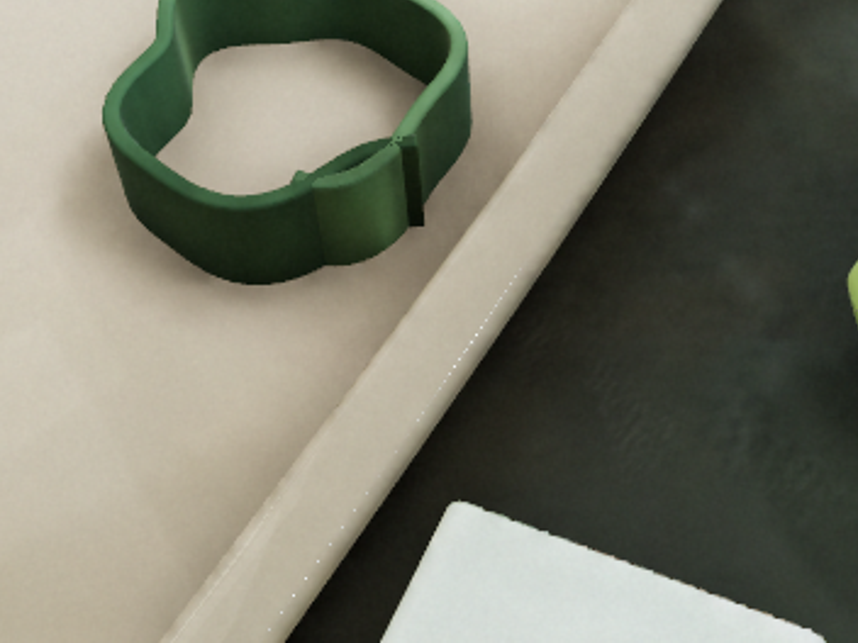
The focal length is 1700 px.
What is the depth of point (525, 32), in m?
0.234
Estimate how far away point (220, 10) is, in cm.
22.3
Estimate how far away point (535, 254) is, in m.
0.199
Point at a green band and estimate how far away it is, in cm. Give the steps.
Position in the image: (288, 6)
Endpoints: (152, 44), (431, 192)
Apparent span = √((431 - 152)² + (192 - 44)²) = 316 px
True span ≈ 3.9 cm
Depth = focal length × true span / apparent span = 1700 × 3.9 / 316 = 21.0 cm
